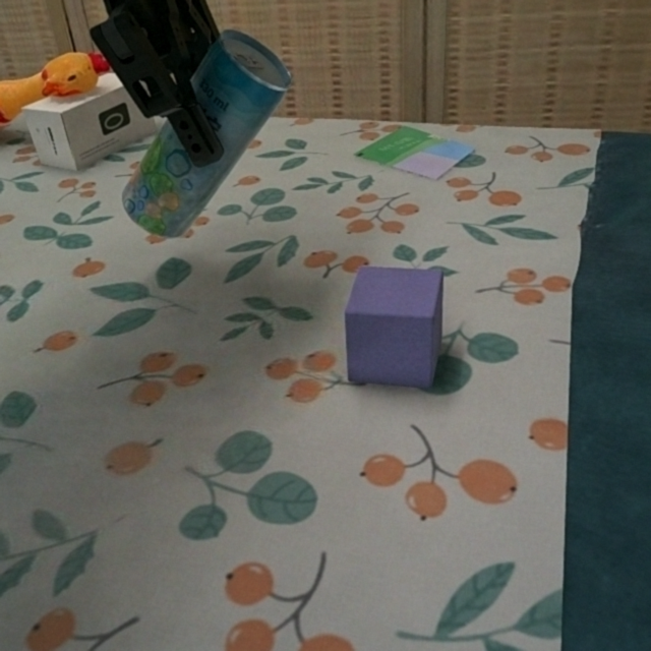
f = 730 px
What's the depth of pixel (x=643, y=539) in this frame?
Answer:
13.0 inches
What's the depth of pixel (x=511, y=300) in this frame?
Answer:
19.6 inches
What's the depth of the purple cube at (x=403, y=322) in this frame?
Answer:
15.9 inches
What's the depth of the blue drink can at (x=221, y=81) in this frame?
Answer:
17.9 inches
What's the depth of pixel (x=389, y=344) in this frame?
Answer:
16.3 inches
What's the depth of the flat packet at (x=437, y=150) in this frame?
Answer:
28.5 inches
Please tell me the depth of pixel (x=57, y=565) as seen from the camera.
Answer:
13.4 inches
